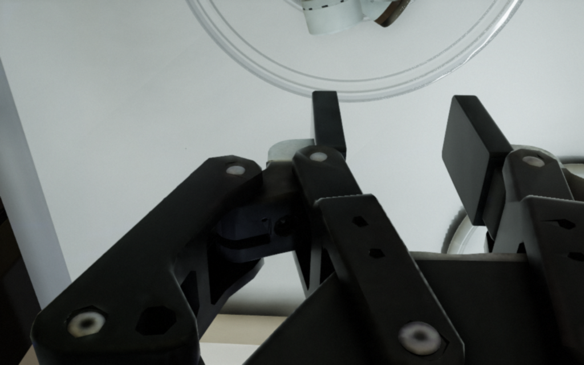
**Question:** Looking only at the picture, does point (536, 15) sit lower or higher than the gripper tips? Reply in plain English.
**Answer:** Point (536, 15) is higher in the picture.

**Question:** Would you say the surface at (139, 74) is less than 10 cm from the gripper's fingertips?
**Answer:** No

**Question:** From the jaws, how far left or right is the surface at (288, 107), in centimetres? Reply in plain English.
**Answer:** Close to 3.1 cm left.

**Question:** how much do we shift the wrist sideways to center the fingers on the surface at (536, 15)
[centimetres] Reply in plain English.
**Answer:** 7.8 cm right or so.

